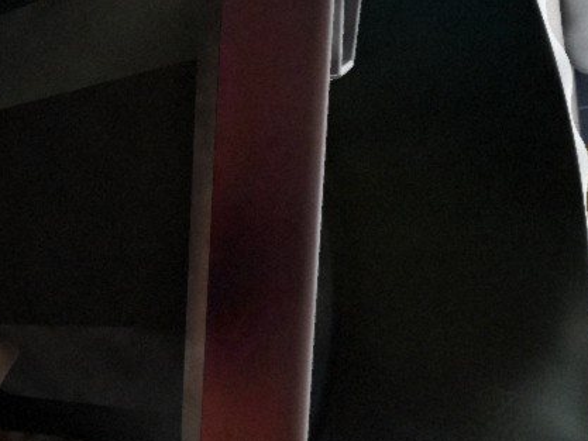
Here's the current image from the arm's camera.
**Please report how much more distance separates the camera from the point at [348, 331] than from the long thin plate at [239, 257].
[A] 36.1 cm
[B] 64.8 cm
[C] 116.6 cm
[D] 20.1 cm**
D

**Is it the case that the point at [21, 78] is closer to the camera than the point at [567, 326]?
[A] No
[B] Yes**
B

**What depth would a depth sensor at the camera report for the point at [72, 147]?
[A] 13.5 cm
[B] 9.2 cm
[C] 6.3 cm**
B

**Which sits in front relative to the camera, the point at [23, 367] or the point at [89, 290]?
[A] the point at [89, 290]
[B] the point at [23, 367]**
A

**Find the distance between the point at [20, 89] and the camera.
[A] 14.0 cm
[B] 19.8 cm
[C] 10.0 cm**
C

